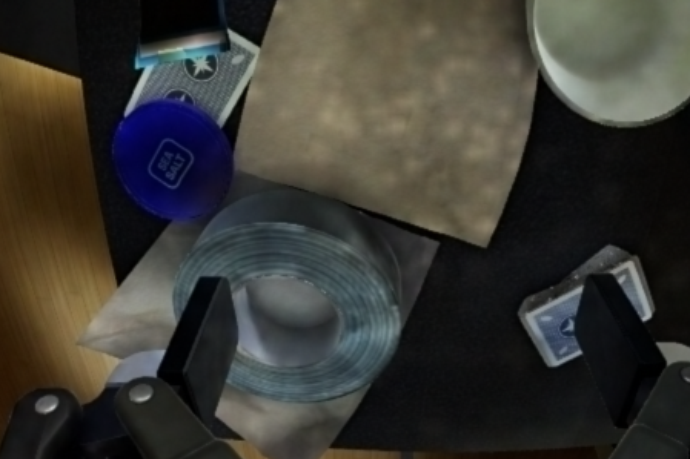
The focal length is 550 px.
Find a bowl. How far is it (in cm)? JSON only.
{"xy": [587, 23], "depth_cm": 29.6}
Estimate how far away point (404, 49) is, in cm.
31.1
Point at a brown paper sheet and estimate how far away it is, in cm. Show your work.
Location: (431, 49)
Endpoints: (268, 23), (533, 111)
Span in pixels = √((533 − 268)² + (111 − 23)²) = 279 px
Real span ≈ 16.8 cm
Depth = focal length × real span ÷ span in pixels = 550 × 16.8 ÷ 279 = 33.1 cm
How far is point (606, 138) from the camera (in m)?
0.336
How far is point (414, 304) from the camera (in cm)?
39.5
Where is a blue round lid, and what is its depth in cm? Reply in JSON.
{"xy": [195, 171], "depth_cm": 34.3}
